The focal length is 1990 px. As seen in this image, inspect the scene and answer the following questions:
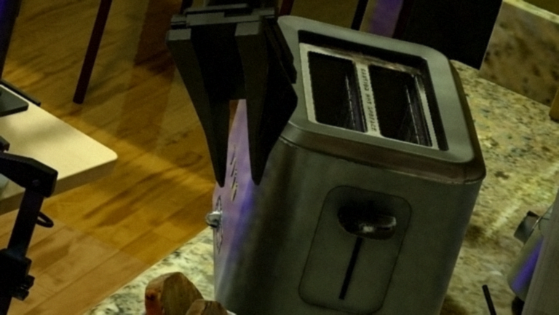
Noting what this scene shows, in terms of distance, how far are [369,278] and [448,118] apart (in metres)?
0.154

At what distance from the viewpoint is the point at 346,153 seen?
1.561 meters

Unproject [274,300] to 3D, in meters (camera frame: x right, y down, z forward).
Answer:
(-0.004, 0.115, 1.614)

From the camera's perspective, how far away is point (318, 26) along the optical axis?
1766 millimetres

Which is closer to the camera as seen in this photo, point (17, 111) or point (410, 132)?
point (410, 132)

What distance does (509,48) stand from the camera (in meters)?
2.282

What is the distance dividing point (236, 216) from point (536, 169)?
575mm

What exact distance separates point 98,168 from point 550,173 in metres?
0.480

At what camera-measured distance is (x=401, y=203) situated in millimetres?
1583

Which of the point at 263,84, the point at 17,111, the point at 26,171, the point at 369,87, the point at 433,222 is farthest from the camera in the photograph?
the point at 17,111

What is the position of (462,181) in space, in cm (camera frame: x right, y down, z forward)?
(14.5, 1.9, 157.7)

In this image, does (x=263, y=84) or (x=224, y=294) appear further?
(x=224, y=294)

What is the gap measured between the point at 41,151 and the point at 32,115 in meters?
0.079

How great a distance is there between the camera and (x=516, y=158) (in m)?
2.127

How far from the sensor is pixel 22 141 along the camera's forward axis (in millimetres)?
2102

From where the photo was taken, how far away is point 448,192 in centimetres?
157.8

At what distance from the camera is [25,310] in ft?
11.002

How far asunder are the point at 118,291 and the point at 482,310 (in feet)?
1.133

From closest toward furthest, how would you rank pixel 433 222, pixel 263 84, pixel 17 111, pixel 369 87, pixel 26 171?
pixel 263 84, pixel 433 222, pixel 369 87, pixel 26 171, pixel 17 111

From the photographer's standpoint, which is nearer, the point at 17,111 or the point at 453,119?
the point at 453,119

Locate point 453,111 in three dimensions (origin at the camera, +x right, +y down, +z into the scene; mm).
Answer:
(146, -38, 1671)

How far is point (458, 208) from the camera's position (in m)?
1.590

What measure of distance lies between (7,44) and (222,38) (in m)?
0.707
